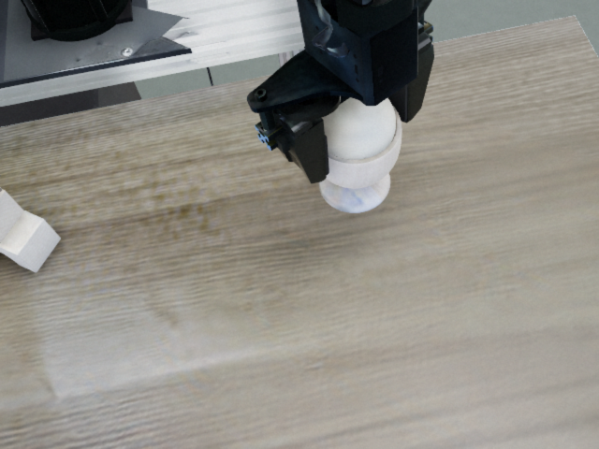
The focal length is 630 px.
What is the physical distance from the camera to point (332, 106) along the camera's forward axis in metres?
0.28

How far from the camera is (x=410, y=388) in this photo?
1.274 feet

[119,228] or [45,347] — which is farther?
[119,228]

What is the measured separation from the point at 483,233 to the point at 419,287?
0.06 metres

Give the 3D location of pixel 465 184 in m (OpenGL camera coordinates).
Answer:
(0.119, 0.028, -0.454)

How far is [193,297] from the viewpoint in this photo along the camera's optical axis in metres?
0.43

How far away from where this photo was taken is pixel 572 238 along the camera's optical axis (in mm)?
428

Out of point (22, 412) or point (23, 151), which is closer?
point (22, 412)

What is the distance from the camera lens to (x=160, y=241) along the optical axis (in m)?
0.45

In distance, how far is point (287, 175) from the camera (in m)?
0.47

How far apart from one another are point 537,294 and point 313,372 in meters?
0.15

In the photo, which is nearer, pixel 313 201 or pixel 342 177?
pixel 342 177

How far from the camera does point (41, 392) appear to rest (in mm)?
405

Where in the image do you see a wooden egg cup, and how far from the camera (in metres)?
(372,174), 0.325 metres

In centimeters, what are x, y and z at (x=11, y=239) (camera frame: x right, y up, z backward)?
(-19.3, -1.0, -42.5)

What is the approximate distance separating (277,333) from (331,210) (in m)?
0.10

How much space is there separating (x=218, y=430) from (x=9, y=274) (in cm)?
19.0

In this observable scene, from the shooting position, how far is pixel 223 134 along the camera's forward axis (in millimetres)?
492
